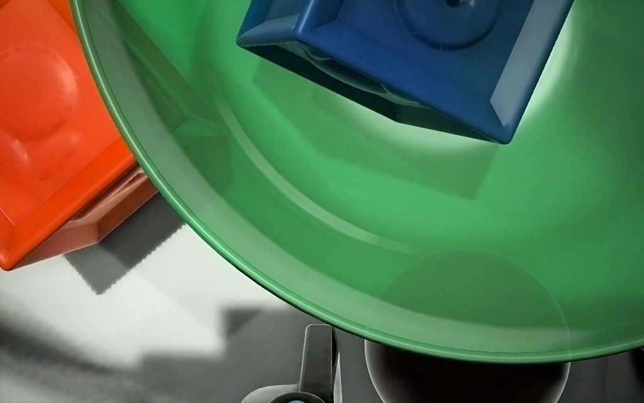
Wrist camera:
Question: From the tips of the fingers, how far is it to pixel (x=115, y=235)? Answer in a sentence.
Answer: From the end effector fingertips to pixel (x=115, y=235) it is 109 mm.

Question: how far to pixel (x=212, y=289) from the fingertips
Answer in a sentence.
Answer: Distance from the claw tips to pixel (x=212, y=289) is estimated at 78 mm.

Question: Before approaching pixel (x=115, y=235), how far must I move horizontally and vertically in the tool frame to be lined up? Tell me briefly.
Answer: It's 102 mm left and 21 mm up.

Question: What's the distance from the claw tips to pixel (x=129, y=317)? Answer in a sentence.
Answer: From the fingertips, the distance to pixel (x=129, y=317) comes to 102 mm.

